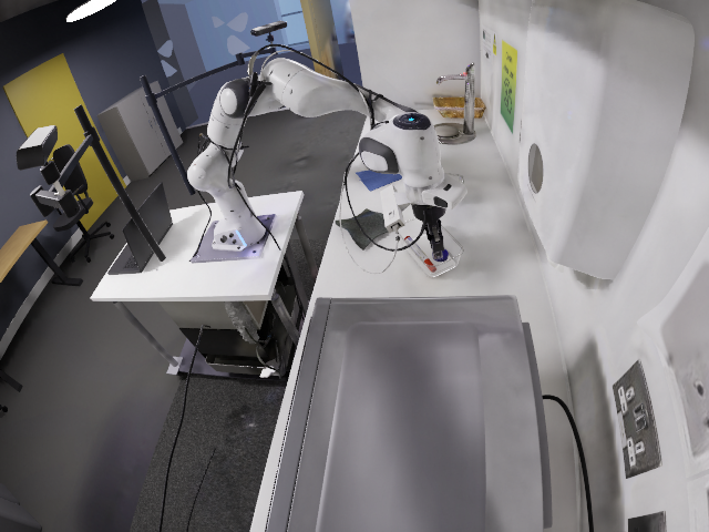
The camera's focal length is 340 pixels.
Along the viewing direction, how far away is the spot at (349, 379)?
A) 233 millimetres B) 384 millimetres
B
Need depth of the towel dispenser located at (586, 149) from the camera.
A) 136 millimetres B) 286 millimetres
B
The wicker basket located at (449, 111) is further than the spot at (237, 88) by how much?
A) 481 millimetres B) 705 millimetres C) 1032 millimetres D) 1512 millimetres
B
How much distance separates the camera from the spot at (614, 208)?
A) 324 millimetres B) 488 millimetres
A
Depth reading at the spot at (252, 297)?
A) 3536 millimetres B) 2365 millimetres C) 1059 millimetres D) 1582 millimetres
C
